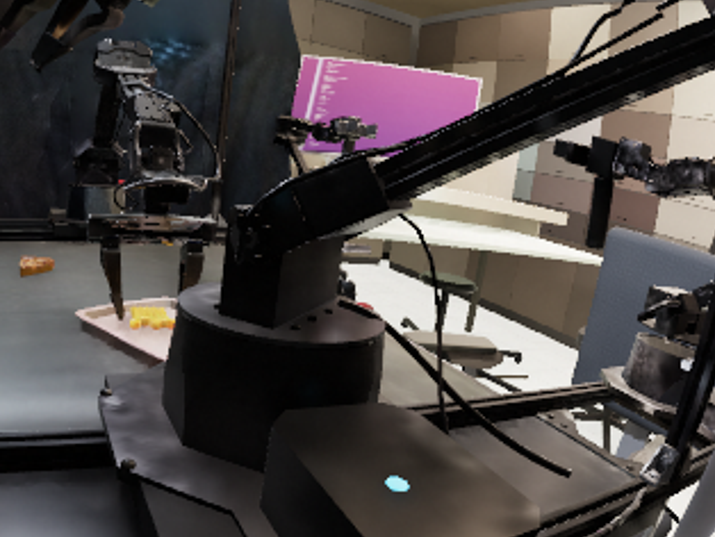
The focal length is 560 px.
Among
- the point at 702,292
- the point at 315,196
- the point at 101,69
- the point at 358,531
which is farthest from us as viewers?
the point at 101,69

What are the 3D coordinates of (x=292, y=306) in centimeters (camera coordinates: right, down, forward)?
(-3.5, 2.0, 30.1)

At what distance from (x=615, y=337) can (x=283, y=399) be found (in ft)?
3.863

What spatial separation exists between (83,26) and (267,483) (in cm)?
34.7

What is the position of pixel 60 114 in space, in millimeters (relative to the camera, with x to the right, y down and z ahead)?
(-708, -402, 1218)

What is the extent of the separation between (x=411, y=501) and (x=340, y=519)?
0.097 ft

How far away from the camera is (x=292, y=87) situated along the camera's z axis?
1534 millimetres

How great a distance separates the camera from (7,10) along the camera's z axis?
296 mm

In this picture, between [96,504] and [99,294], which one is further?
[99,294]

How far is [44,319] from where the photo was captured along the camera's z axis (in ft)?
1.850

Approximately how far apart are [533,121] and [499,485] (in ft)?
0.532

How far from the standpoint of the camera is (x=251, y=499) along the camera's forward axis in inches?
9.92

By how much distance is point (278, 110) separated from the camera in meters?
1.549

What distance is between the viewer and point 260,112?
59.44 inches

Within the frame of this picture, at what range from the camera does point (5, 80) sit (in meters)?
1.058

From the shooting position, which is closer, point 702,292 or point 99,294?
point 702,292

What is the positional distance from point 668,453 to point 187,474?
1.236 feet

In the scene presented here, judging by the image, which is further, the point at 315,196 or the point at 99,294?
the point at 99,294

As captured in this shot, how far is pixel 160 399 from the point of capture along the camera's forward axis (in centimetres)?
33.7

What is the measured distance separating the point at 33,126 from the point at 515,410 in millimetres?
1210

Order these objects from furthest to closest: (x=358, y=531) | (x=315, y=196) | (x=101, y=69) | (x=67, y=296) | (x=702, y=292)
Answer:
(x=101, y=69)
(x=67, y=296)
(x=702, y=292)
(x=315, y=196)
(x=358, y=531)

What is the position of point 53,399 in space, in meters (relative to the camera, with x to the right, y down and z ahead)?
(-0.238, 0.101, 0.389)

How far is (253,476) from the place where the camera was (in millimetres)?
272
